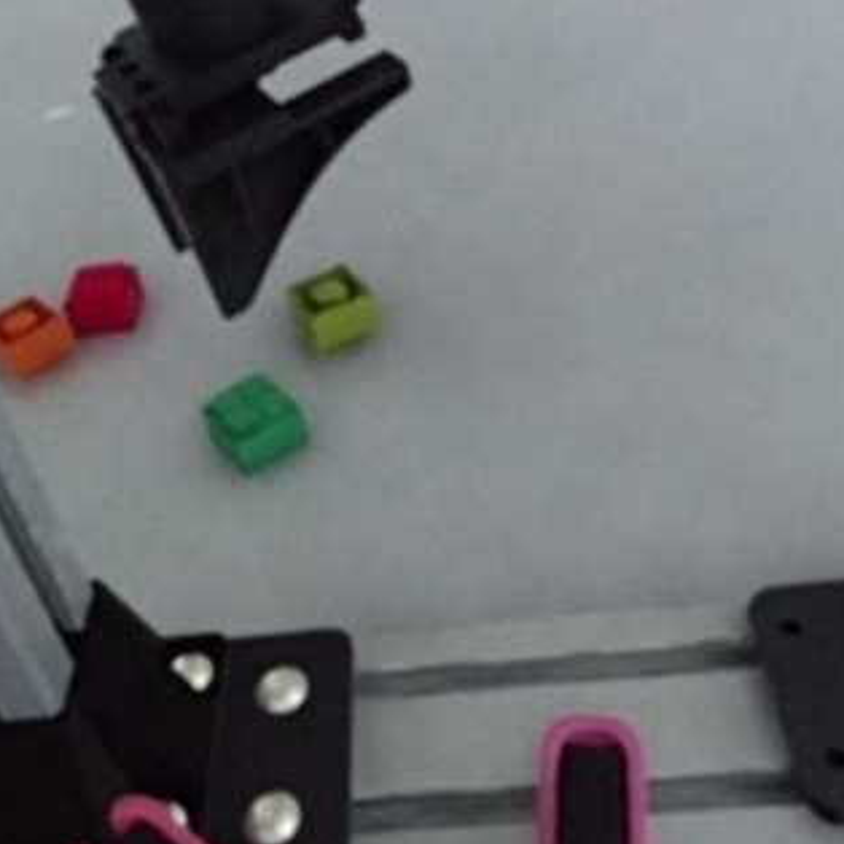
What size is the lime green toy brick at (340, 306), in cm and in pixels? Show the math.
Physical size ≈ 3.9 cm
Endpoints: (296, 324), (373, 293)
Size in the image = √((373 - 296)² + (324 - 293)²) = 83 px
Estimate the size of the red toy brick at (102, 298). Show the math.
Physical size ≈ 4.2 cm
Endpoints: (62, 304), (145, 293)
Size in the image = √((145 - 62)² + (304 - 293)²) = 84 px
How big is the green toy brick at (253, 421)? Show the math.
Physical size ≈ 3.7 cm
Endpoints: (232, 384), (276, 460)
Size in the image = √((276 - 232)² + (460 - 384)²) = 88 px
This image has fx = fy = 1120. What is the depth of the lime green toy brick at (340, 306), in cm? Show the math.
Distance from the camera = focal length · physical size / size in the image = 1120 · 3.9 / 83 = 52.6 cm
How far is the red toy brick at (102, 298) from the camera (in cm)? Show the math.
Distance from the camera = focal length · physical size / size in the image = 1120 · 4.2 / 84 = 56.0 cm
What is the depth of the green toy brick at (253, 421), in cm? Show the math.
Distance from the camera = focal length · physical size / size in the image = 1120 · 3.7 / 88 = 47.1 cm
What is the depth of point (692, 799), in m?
0.296
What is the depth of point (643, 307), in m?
0.508
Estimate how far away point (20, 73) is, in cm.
85.9
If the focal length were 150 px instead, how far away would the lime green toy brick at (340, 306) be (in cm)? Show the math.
Distance from the camera = focal length · physical size / size in the image = 150 · 3.9 / 83 = 7.0 cm
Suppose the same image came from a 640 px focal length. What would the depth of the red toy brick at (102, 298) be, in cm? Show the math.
Distance from the camera = focal length · physical size / size in the image = 640 · 4.2 / 84 = 32.0 cm
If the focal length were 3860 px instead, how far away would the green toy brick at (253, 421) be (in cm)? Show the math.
Distance from the camera = focal length · physical size / size in the image = 3860 · 3.7 / 88 = 162.3 cm
